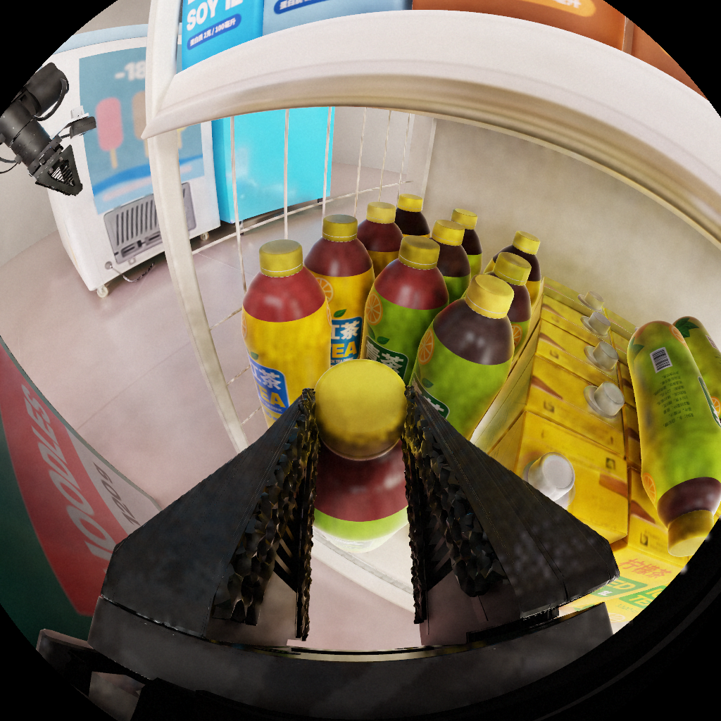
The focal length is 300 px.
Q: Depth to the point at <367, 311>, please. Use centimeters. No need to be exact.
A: 25 centimeters
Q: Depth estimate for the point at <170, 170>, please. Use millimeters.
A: 121 millimeters
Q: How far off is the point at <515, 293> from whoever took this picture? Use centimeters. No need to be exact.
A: 22 centimeters
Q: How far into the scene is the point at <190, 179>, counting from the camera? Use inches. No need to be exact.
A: 32 inches
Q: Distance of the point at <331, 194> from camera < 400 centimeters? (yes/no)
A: Yes
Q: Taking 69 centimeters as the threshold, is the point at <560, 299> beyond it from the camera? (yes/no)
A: No
